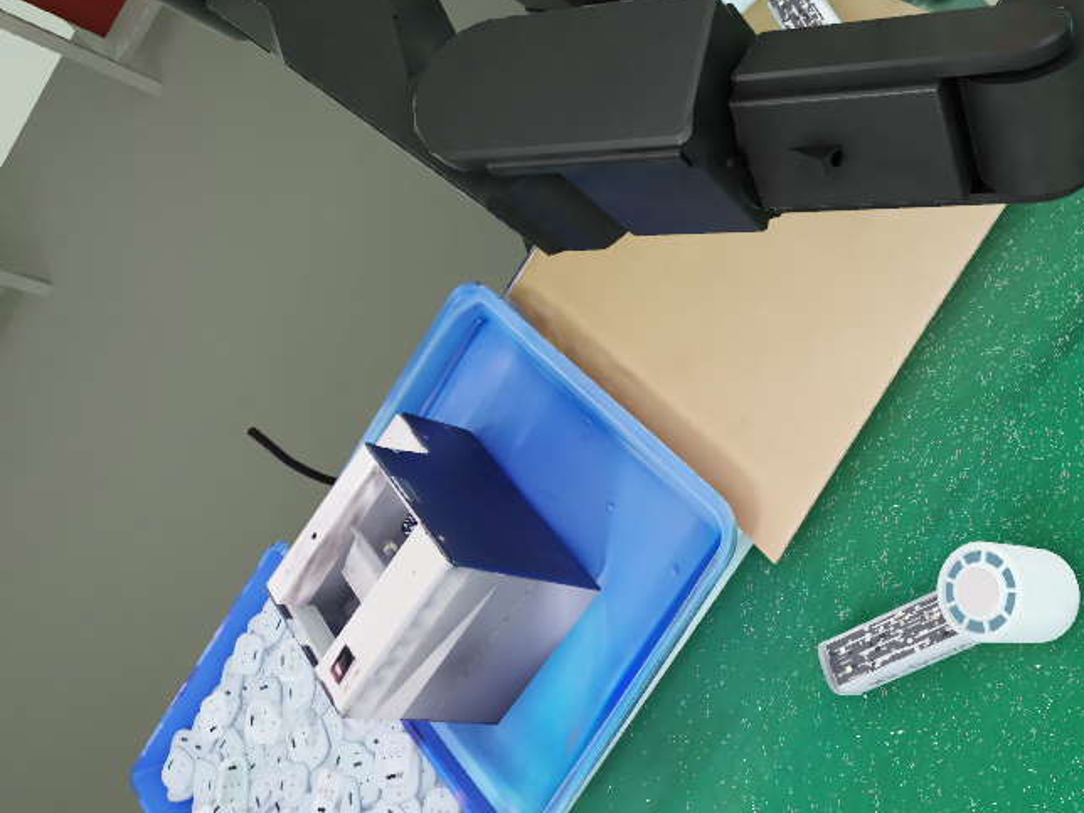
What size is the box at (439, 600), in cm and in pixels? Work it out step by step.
Physical size ≈ 18.4 cm
Edge pixels: (318, 508), (536, 674)
Size in the image = √((536 - 318)² + (674 - 508)²) = 274 px
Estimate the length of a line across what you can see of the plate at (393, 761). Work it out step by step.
Physical size ≈ 3.6 cm
Edge pixels: (392, 787), (395, 733)
Size in the image = √((395 - 392)² + (787 - 733)²) = 54 px
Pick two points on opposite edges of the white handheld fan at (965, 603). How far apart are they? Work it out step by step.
Physical size ≈ 14.7 cm
Edge pixels: (826, 642), (1073, 574)
Size in the image = √((1073 - 826)² + (642 - 574)²) = 256 px
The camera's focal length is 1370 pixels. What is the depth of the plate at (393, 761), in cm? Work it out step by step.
Distance from the camera = focal length · physical size / size in the image = 1370 · 3.6 / 54 = 91.3 cm
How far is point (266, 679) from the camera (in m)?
1.060
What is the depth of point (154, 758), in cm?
111.2
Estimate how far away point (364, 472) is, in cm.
87.9
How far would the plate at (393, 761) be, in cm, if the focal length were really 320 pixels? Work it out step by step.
Distance from the camera = focal length · physical size / size in the image = 320 · 3.6 / 54 = 21.3 cm
